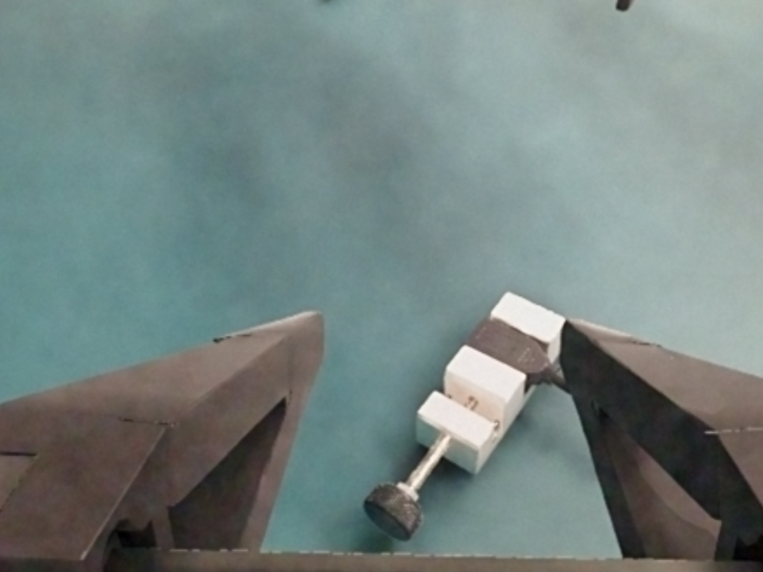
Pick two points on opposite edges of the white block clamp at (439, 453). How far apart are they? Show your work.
True size ≈ 7.0 cm
Edges: (385, 533), (501, 364)
Apparent size = √((501 - 385)² + (533 - 364)²) = 205 px
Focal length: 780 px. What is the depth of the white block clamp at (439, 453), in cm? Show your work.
Distance from the camera = focal length · true size / apparent size = 780 · 7.0 / 205 = 26.6 cm
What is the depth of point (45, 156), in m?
0.415
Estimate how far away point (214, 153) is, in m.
0.412
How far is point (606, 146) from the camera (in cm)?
40.4
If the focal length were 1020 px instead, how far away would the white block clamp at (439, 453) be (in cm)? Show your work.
Distance from the camera = focal length · true size / apparent size = 1020 · 7.0 / 205 = 34.8 cm
